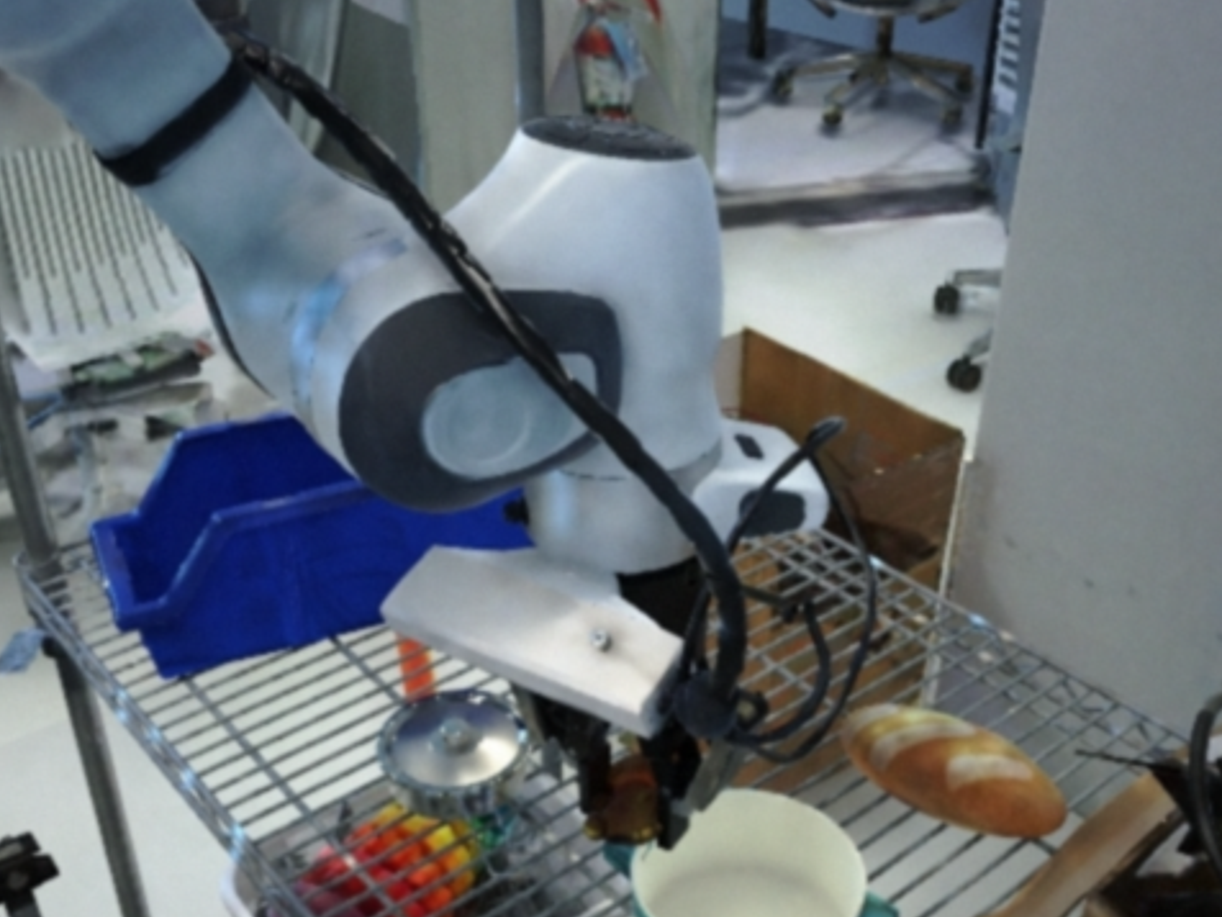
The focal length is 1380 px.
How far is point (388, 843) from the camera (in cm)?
131.4
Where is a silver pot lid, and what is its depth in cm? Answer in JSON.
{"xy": [412, 753], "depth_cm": 86.1}
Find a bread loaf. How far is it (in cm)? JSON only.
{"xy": [912, 741], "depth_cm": 82.7}
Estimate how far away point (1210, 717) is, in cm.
53.7
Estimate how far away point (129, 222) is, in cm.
214.2
